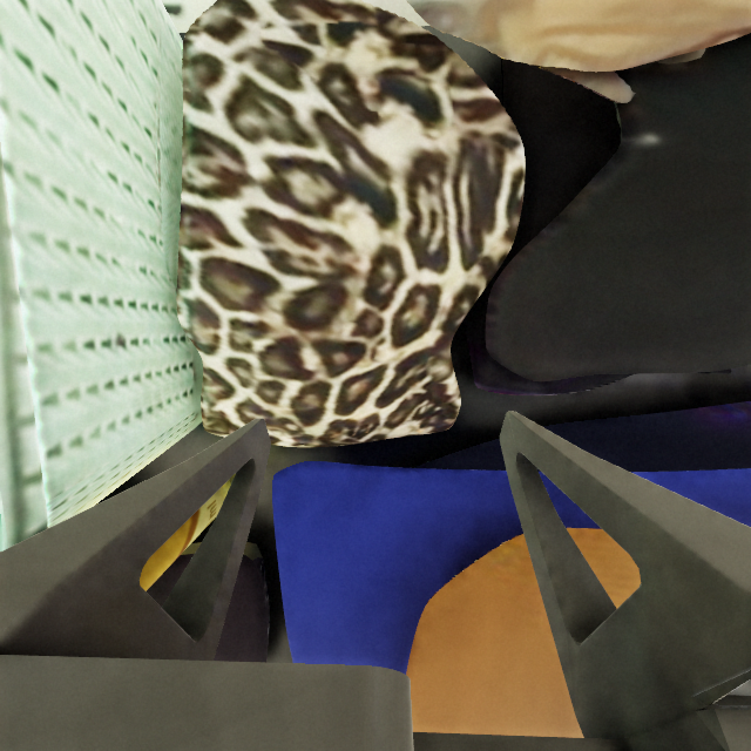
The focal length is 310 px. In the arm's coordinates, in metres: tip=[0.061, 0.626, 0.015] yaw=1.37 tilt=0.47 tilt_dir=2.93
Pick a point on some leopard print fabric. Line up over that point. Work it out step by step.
Leopard print fabric: at (320, 296)
Where the gripper would land: (383, 400)
Gap right in the image ~ -0.028 m
Gap up in the image ~ 0.052 m
Image right, in the arm's axes = (cos(yaw), sin(yaw)) = (cos(1.37), sin(1.37)) = (0.199, 0.980)
Image up, in the arm's axes = (-sin(yaw), cos(yaw)) = (-0.980, 0.199)
Move = gap right * image right + gap up * image up = -0.028 * (0.199, 0.980) + 0.052 * (-0.980, 0.199) = (-0.057, -0.017) m
New position = tip + move = (0.061, 0.626) + (-0.057, -0.017) = (0.004, 0.609) m
Distance to move = sqrt((-0.057)**2 + (-0.017)**2) = 0.059 m
Already lined up (within 0.02 m)? 0.059 >= 0.02, so no
